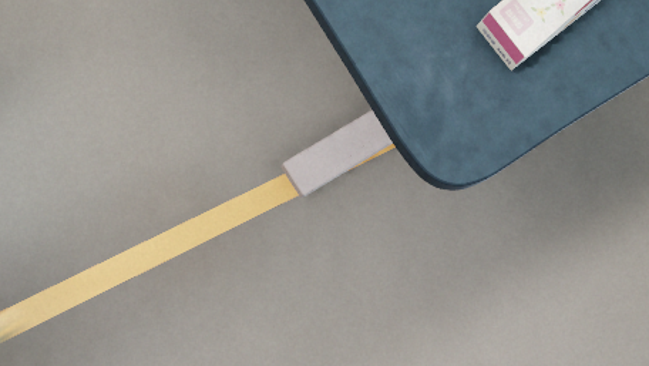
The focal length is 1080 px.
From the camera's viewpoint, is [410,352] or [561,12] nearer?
[561,12]

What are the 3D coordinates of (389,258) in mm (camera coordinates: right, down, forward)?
(115, 135, 1939)

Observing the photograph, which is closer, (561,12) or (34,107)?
(561,12)

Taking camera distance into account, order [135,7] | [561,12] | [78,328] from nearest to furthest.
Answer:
1. [561,12]
2. [78,328]
3. [135,7]

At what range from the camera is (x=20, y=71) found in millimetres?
1887

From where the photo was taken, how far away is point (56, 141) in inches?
73.65

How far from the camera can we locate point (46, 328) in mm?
1794

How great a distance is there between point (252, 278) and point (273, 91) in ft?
1.137

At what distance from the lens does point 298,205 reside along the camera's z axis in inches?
75.93

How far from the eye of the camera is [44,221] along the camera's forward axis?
1835mm

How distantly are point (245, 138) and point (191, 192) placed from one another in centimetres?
14.1

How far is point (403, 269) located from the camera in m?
1.939

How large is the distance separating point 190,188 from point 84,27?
35.3 cm

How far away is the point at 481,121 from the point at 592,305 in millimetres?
887

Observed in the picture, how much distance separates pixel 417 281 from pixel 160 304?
460mm

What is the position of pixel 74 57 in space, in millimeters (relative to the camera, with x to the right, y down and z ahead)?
(-449, -226, 1912)

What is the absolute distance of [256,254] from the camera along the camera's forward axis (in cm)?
189.4

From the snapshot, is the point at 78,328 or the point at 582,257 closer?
the point at 78,328

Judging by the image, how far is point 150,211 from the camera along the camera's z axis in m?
1.875

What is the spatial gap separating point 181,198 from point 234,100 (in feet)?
0.681

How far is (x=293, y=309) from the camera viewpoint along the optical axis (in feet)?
6.181

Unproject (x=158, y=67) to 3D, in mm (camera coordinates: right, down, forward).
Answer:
(-301, -209, 1938)

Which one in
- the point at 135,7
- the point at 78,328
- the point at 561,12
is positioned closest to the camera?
the point at 561,12
